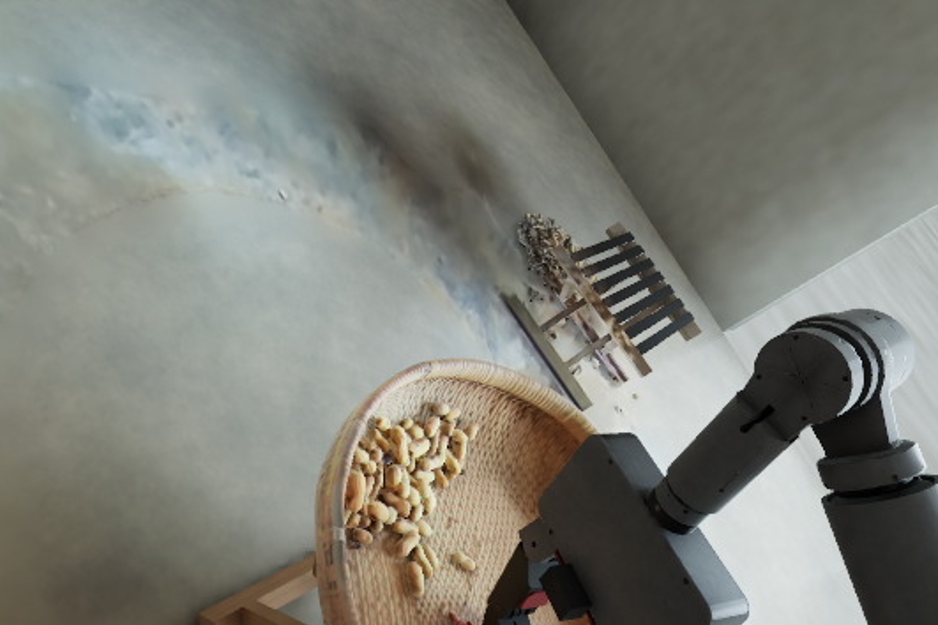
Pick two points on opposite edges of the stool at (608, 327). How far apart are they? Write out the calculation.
True span: about 33.3 cm
Edge pixels: (551, 250), (644, 376)
Span in the image = sqrt((644 - 551)^2 + (376 - 250)^2) = 157 px
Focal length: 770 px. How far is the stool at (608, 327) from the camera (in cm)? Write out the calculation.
Depth = focal length * true span / span in the image = 770 * 33.3 / 157 = 163.3 cm
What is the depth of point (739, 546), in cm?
186.7
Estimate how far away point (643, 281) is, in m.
1.782
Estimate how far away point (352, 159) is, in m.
1.799
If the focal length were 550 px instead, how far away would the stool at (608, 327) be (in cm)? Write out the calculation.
Depth = focal length * true span / span in the image = 550 * 33.3 / 157 = 116.7 cm
